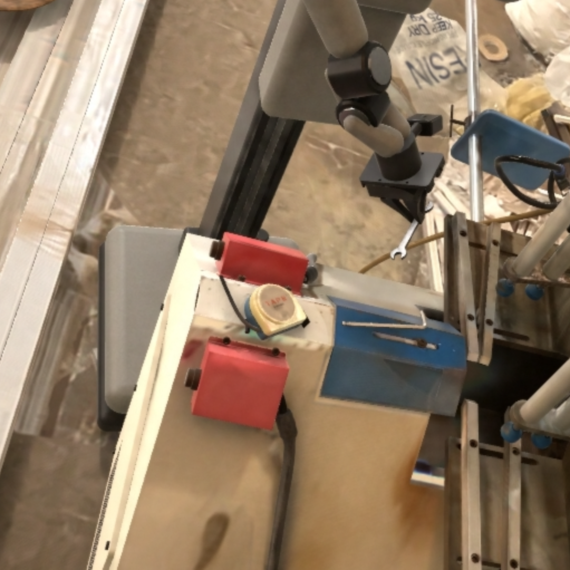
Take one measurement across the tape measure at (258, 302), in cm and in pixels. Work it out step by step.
Physical span ≈ 6.8 cm
Edge pixels: (237, 316), (283, 287)
Span in the image = √((283 - 237)² + (316 - 287)²) = 54 px
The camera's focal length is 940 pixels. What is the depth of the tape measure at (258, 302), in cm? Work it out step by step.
Depth = focal length × physical span / span in the image = 940 × 6.8 / 54 = 118.4 cm
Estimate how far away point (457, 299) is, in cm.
136.5
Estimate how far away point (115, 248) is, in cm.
216.8
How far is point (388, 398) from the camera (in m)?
1.190
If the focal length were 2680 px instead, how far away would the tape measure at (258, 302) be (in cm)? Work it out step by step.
Depth = focal length × physical span / span in the image = 2680 × 6.8 / 54 = 337.5 cm
